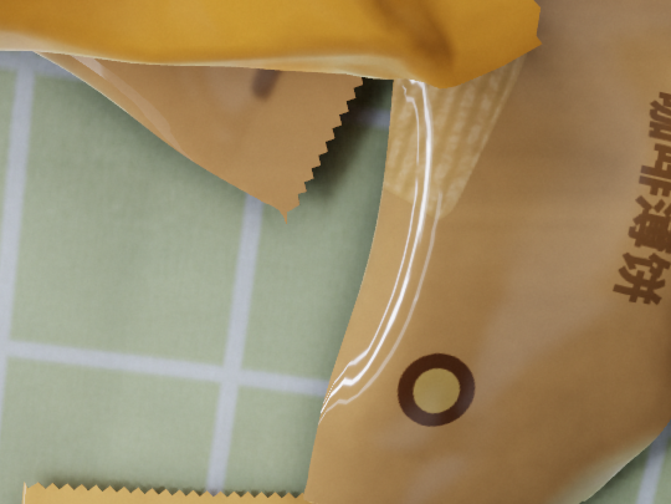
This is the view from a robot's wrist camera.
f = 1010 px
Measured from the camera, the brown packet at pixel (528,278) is 15.5 centimeters away.
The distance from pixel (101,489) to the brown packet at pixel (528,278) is 8.3 centimeters.
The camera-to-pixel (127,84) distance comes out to 15.4 centimeters.
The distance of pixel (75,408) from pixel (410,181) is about 7.1 centimeters.
